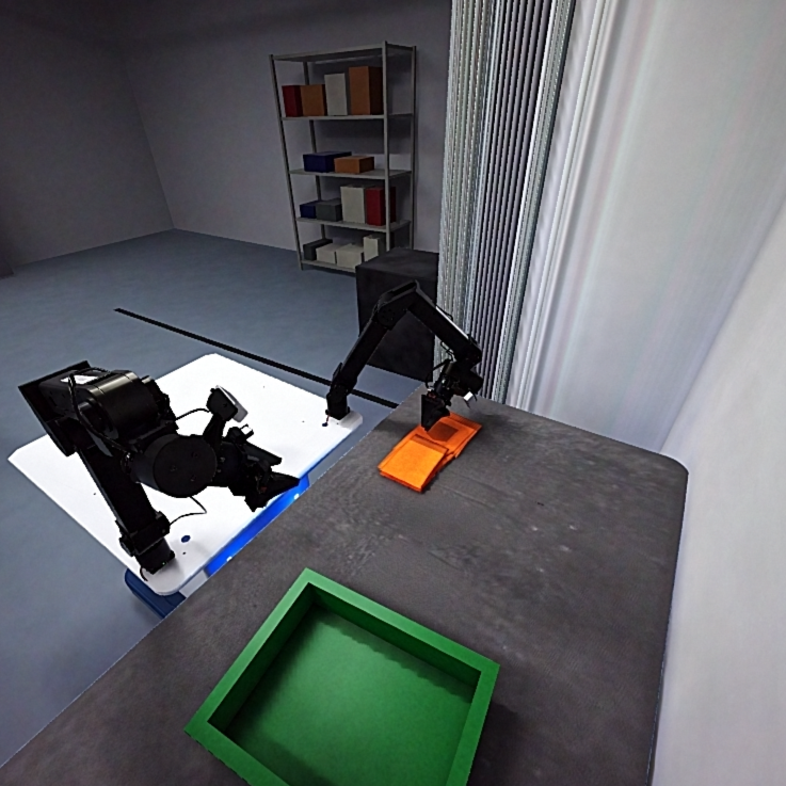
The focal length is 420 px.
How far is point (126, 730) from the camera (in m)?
0.631
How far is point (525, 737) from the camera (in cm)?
60.8
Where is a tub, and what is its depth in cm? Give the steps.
Location: (347, 725)
Edge pixels: (235, 661), (468, 777)
Size in pixels = sqrt((468 - 235)^2 + (777 - 661)^2) = 260 px
Physical size ≈ 35.8 cm
Depth = focal length * physical size / size in pixels = 420 * 35.8 / 260 = 57.8 cm
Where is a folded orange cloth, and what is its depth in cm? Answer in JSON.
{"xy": [424, 462], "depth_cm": 105.4}
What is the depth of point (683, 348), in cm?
141.4
